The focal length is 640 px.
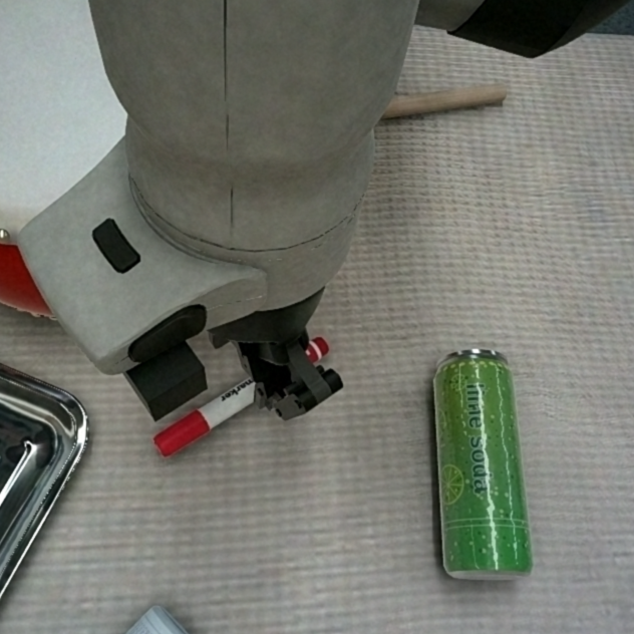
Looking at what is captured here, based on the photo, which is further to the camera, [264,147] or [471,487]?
[471,487]

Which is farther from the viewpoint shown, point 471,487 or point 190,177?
point 471,487

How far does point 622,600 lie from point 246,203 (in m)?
0.403

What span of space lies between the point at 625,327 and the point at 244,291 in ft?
1.358

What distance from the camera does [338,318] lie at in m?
0.505

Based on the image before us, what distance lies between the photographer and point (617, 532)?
0.452m

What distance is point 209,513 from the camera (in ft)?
1.403

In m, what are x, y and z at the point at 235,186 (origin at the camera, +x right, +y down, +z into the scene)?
(-0.024, -0.038, 0.187)

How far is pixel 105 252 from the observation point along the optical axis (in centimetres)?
22.3

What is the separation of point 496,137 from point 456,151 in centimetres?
4.4

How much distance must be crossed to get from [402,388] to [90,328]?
30.6 centimetres

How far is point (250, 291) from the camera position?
0.229m

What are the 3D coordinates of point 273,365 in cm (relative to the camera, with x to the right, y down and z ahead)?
(-2.4, 2.7, 35.5)

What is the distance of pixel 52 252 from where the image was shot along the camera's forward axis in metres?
0.228

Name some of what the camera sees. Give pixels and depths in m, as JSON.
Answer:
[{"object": "wooden drumstick", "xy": [499, 92], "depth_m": 0.611}, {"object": "green can", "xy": [466, 434], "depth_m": 0.417}]

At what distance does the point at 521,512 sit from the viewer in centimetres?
39.8

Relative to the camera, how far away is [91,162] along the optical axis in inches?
15.22

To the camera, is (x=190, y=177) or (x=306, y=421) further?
(x=306, y=421)
